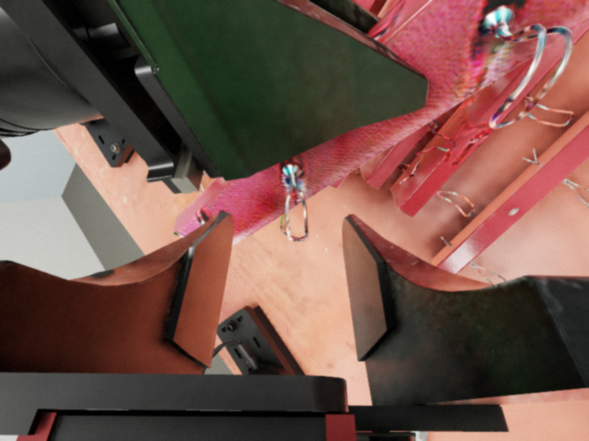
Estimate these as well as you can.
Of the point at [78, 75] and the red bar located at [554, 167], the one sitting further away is the red bar located at [554, 167].
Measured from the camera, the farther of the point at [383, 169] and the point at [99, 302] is the point at [383, 169].
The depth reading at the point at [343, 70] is 10.1 centimeters.
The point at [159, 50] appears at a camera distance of 8.0 centimeters.
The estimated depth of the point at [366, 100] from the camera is 11.1 centimeters.
